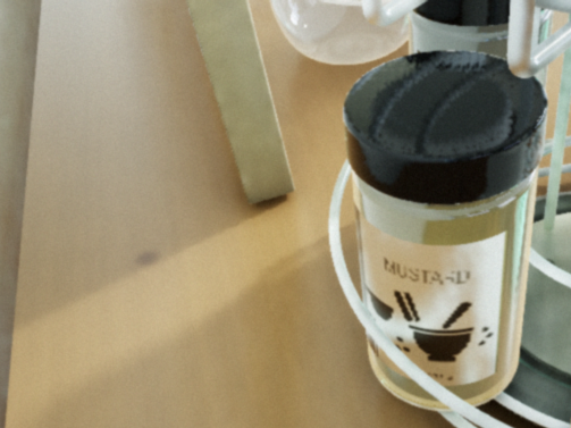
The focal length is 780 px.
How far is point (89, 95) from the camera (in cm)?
40.7
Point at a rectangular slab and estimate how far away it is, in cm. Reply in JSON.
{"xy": [241, 53], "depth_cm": 27.5}
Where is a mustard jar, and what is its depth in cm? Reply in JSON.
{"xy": [404, 140], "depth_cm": 16.4}
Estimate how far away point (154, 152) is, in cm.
35.9
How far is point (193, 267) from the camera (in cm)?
29.7
